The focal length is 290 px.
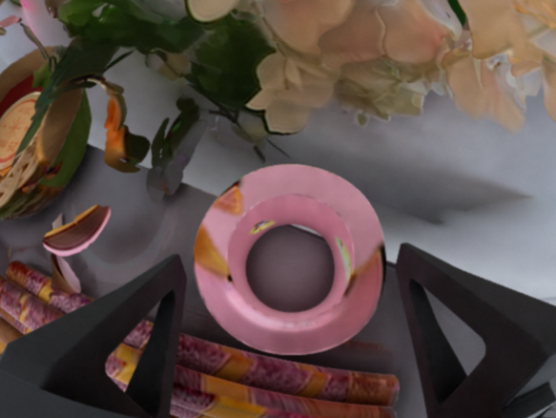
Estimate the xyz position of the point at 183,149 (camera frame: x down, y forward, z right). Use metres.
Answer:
(-0.037, 0.173, -0.058)

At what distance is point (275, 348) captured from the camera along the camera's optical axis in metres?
0.10

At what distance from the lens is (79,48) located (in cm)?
13.1

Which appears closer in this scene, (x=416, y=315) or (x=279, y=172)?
(x=416, y=315)

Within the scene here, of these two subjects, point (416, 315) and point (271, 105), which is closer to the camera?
point (416, 315)

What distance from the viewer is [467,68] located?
85mm

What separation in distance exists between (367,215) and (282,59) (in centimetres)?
7.8

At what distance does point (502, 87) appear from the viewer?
0.265ft

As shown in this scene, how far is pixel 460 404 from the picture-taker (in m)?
0.06

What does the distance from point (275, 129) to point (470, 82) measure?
0.282ft

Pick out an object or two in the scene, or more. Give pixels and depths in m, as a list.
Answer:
- peach blossom spray (512, 41): 0.057 m
- pink ribbon roll (224, 245): 0.107 m

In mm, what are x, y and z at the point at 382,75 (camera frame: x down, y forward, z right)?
(-58, 114, 46)

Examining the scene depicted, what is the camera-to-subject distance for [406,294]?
0.10 m

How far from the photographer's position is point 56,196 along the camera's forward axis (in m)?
0.16

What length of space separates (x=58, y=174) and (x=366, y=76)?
185 mm

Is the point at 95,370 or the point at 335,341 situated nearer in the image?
the point at 95,370

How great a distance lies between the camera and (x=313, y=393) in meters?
0.11

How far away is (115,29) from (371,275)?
18.0cm
